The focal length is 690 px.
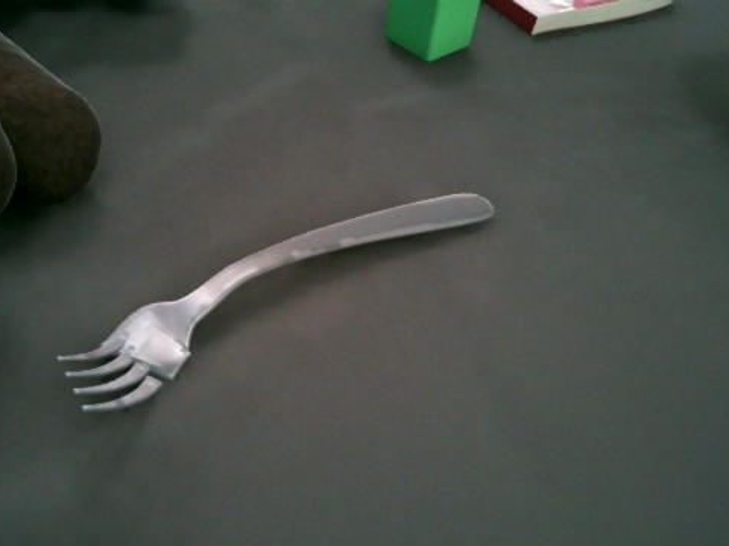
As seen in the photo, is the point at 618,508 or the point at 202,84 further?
the point at 202,84

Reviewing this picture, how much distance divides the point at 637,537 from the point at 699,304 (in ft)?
0.297

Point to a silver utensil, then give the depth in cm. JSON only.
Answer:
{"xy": [157, 337], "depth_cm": 18.9}

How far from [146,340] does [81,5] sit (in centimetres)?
22.2

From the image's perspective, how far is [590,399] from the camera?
0.642ft

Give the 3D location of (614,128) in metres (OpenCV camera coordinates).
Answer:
(0.106, -0.061, 0.300)

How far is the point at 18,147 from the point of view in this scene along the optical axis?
197 millimetres

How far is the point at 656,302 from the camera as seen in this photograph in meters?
0.227

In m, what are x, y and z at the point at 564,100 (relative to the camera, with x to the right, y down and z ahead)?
(0.088, -0.076, 0.312)

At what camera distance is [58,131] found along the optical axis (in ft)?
0.671

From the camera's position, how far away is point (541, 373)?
20.0 centimetres

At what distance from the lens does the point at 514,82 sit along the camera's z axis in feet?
1.048

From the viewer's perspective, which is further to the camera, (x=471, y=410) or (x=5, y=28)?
(x=5, y=28)

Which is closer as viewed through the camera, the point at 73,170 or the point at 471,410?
the point at 471,410

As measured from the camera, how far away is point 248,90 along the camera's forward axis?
0.291 meters

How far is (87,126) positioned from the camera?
0.213m

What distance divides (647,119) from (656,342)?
133 millimetres

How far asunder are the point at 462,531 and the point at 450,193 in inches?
5.07
